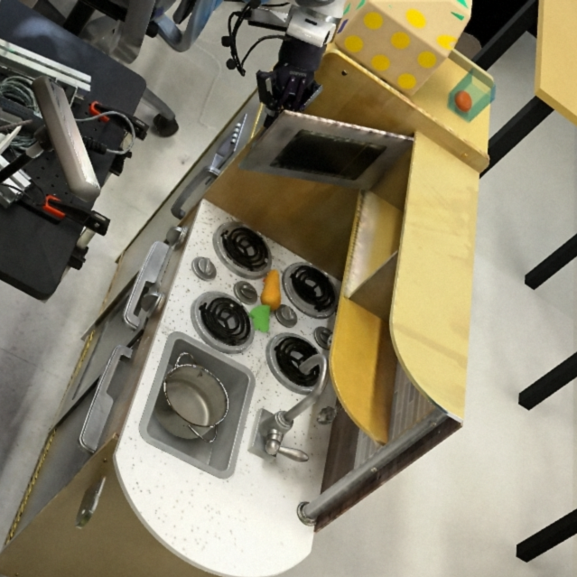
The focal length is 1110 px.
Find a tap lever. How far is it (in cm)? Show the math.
Pixel: (271, 443)
Opposite edges: (266, 442), (306, 453)
Apparent span = √((306 - 266)² + (453 - 442)²) = 41 px
Actual span ≈ 7.4 cm
Distance from the camera = focal length × actual span / apparent span = 1110 × 7.4 / 41 = 200.3 cm
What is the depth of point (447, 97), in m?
2.201
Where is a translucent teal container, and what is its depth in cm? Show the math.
Pixel: (470, 98)
Opposite edges: (454, 113), (488, 78)
Apparent span = √((488 - 454)² + (113 - 78)²) = 49 px
Actual span ≈ 9.7 cm
Distance from the camera = focal length × actual span / apparent span = 1110 × 9.7 / 49 = 219.7 cm
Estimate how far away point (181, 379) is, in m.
2.040
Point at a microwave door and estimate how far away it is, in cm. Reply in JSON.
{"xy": [295, 144], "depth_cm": 198.3}
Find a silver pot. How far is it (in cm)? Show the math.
Pixel: (181, 404)
Opposite edges: (177, 436), (208, 369)
Apparent span = √((208 - 177)² + (436 - 369)²) = 74 px
Actual span ≈ 13.6 cm
Distance from the camera = focal length × actual span / apparent span = 1110 × 13.6 / 74 = 204.0 cm
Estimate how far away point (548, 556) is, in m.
3.203
